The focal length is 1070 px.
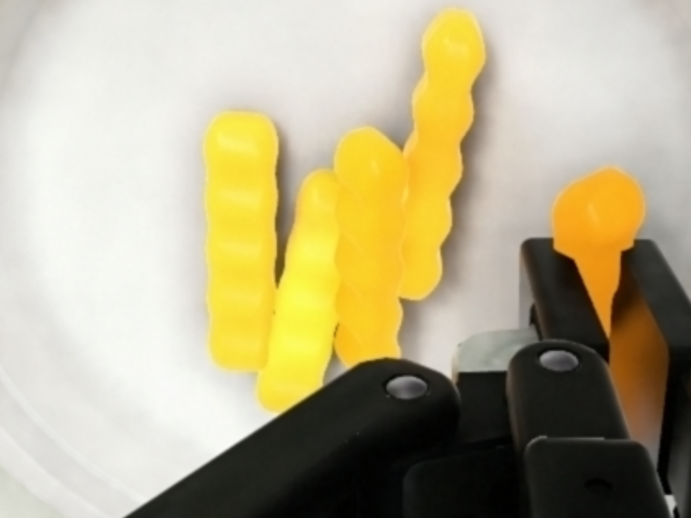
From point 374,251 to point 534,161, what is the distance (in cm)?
3.5

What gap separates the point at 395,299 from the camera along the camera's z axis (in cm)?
19.6

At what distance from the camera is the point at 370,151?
6.95 inches

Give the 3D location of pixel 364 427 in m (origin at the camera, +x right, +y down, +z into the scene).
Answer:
(0.002, 0.018, 0.114)

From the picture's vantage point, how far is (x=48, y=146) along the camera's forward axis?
0.200 metres

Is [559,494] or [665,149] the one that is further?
[665,149]

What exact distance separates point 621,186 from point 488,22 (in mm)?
44

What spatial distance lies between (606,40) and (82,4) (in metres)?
0.091

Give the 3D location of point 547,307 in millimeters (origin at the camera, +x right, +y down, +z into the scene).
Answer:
(27, 6, 145)

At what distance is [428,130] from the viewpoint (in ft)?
0.594

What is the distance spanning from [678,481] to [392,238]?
0.224 feet

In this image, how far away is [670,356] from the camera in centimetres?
13.4

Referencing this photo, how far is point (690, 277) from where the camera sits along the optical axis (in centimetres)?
20.6

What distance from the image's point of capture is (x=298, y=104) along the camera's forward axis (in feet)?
0.631

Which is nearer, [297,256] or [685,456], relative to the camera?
[685,456]

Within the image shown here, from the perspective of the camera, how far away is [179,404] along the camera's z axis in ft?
0.745

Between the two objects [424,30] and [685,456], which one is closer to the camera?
[685,456]

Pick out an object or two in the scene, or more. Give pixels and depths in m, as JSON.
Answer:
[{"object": "orange toy", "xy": [601, 213], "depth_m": 0.153}]
